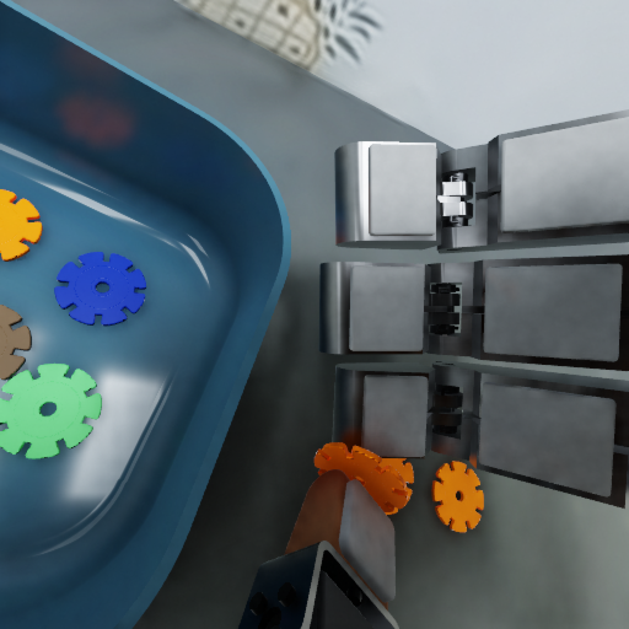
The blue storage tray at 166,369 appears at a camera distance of 5.7 inches.
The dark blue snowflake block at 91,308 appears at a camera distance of 5.5 inches.
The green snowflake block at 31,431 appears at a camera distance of 4.7 inches.
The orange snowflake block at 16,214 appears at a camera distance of 5.5 inches.
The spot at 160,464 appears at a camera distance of 5.1 inches.
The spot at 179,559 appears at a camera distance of 5.1 inches.
